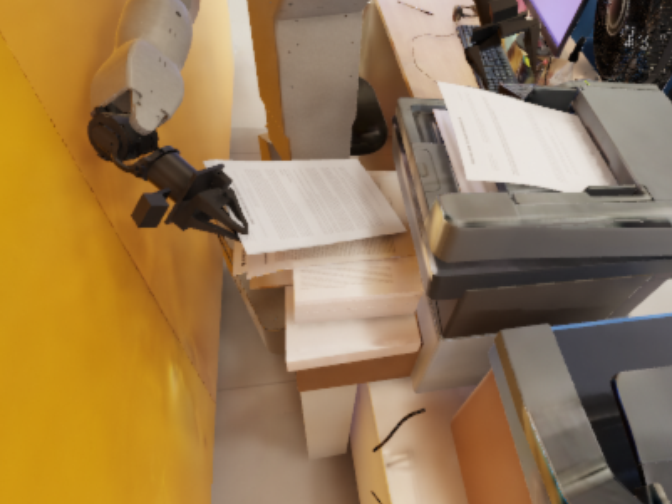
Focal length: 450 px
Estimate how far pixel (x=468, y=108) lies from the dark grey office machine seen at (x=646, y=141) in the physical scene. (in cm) 29.1
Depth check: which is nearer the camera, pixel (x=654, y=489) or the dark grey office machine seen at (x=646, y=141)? pixel (x=654, y=489)
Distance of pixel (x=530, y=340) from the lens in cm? 57.3
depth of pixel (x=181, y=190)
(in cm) 69.8
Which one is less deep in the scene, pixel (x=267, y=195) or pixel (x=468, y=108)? pixel (x=468, y=108)
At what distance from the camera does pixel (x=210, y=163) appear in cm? 80.6
